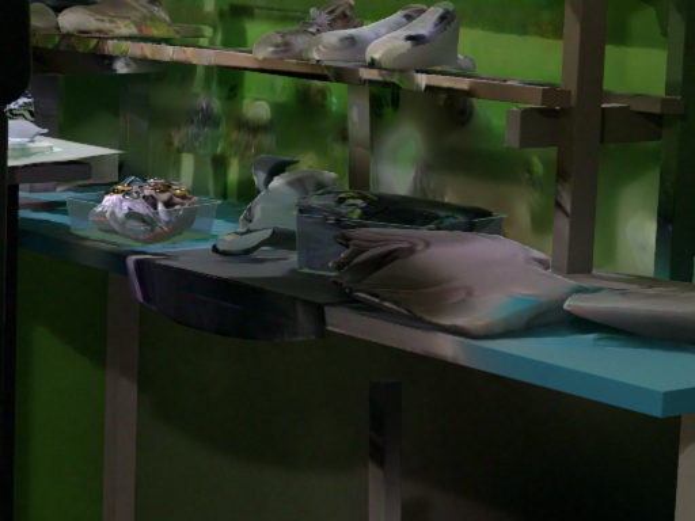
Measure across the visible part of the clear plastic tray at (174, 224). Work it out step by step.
True span ≈ 18.5 cm
Edge pixels: (69, 216), (212, 224)
Span in pixels = √((212 − 69)² + (224 − 216)²) = 143 px
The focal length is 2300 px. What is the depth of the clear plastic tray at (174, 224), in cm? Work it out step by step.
Distance = focal length × true span / span in pixels = 2300 × 18.5 / 143 = 297.6 cm
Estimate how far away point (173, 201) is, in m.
2.966
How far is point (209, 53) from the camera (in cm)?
289.9
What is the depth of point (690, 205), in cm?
264.7
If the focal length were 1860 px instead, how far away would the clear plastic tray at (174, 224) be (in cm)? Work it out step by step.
Distance = focal length × true span / span in pixels = 1860 × 18.5 / 143 = 240.6 cm
